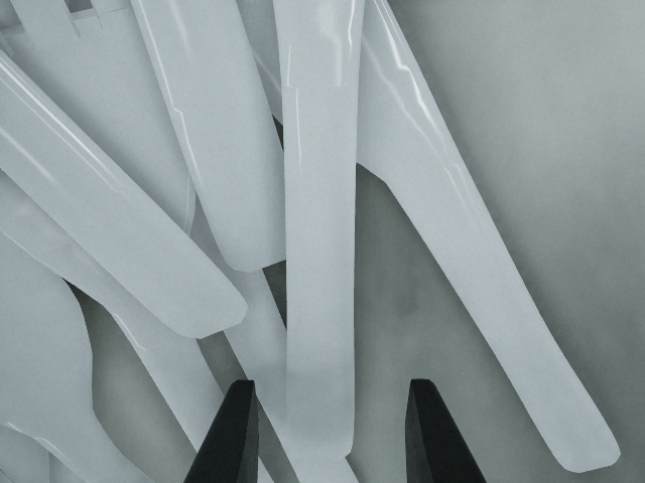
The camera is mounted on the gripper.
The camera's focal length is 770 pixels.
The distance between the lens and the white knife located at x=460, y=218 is 0.10 m.
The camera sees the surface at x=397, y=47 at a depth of 0.08 m.
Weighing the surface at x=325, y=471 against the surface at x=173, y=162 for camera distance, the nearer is the surface at x=173, y=162.
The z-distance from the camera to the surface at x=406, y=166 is 0.10 m.
